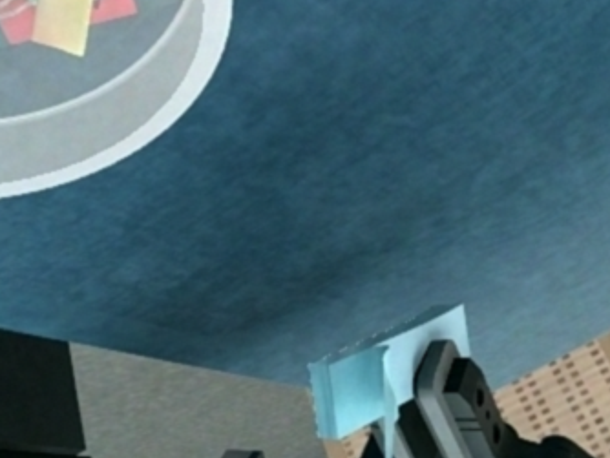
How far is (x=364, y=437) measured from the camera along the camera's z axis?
4.174 ft

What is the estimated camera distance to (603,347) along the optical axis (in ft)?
3.72

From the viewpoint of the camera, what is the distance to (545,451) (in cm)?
23.9

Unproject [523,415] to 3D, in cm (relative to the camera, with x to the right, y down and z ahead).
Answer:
(32.5, 27.6, 116.2)

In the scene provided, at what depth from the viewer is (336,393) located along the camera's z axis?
198 millimetres

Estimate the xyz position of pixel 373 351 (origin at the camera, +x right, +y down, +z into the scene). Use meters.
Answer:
(0.019, 0.033, 0.210)

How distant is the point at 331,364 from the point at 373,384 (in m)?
0.02

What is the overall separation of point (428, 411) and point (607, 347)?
100.1 centimetres

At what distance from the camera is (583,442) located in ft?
3.64

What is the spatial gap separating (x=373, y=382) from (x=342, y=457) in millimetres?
1117

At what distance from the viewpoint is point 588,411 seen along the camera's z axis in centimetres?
111.9

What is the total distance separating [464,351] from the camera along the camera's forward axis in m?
0.25

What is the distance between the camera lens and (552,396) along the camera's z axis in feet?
3.77

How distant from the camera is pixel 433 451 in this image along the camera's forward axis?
0.26 meters

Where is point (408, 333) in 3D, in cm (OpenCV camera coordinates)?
(3.0, 3.0, 22.5)
